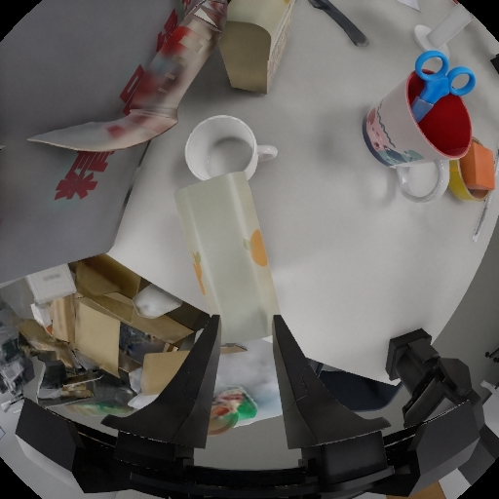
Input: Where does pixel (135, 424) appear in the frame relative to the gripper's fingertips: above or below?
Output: In the frame, pixel (135, 424) is below the gripper's fingertips.
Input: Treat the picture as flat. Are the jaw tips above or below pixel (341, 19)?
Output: The jaw tips appear below pixel (341, 19) in the picture.
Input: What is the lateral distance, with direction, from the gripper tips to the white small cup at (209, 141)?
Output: Maybe 3.9 centimetres to the left.
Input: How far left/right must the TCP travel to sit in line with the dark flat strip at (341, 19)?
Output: It's 12.4 centimetres to the right.
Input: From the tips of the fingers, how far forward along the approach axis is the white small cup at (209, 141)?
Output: About 15.5 centimetres along the axis.
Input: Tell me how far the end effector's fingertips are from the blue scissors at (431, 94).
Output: 23.4 centimetres in a straight line.
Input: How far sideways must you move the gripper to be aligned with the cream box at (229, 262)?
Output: That's 1.0 centimetres to the left.
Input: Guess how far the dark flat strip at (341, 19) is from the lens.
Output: Maybe 16.4 centimetres.
